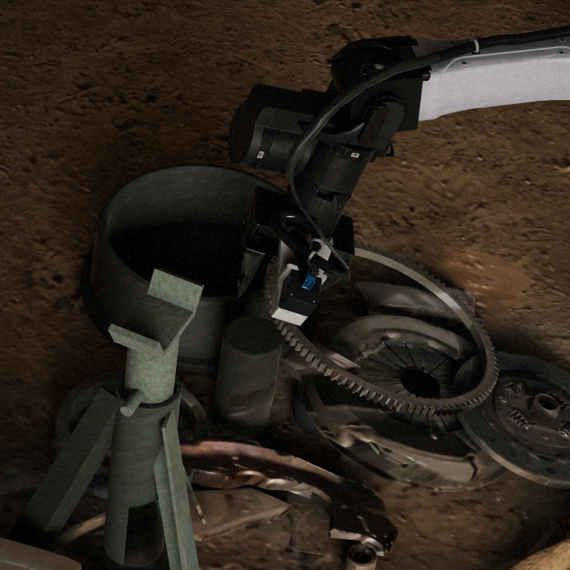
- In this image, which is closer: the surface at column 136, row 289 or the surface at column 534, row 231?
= surface at column 136, row 289
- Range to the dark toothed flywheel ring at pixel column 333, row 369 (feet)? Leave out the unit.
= 5.1
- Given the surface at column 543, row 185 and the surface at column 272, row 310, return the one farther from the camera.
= surface at column 543, row 185
